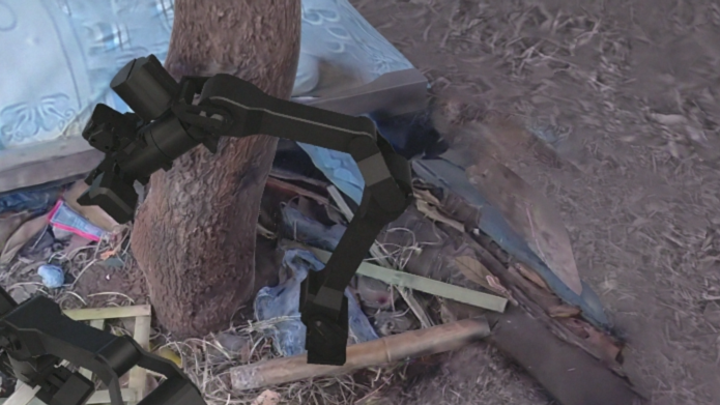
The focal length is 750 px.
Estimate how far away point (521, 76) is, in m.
2.019
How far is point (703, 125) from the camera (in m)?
1.888
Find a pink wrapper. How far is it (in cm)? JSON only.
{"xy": [66, 213], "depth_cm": 154.6}
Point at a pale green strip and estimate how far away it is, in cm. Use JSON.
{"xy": [377, 272], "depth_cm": 145.5}
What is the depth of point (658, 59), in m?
2.154
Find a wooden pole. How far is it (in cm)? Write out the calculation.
Position in the image: (254, 377)
Endpoints: (231, 381), (489, 328)
Size in the image = sqrt((489 - 231)**2 + (381 - 328)**2) = 263 px
Real size ~ 46.2 cm
Depth = focal length * real size / size in the image = 750 * 46.2 / 263 = 131.7 cm
